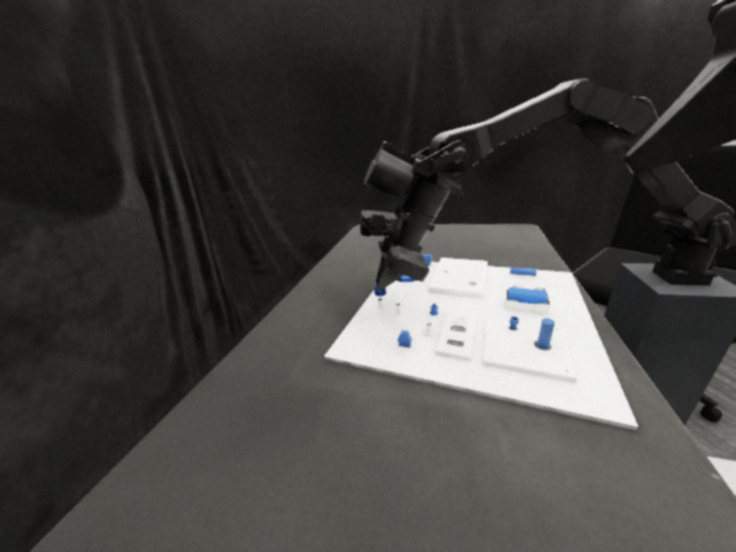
The range from the camera to the white task board at x=576, y=375 is 37 centimetres.
The range from the camera to pixel x=589, y=265 is 126 centimetres.
The range from the camera to pixel x=507, y=350 is 43 centimetres.
The range from the camera to pixel x=547, y=101 is 42 centimetres.
The range from the camera to pixel x=733, y=420 is 109 centimetres.
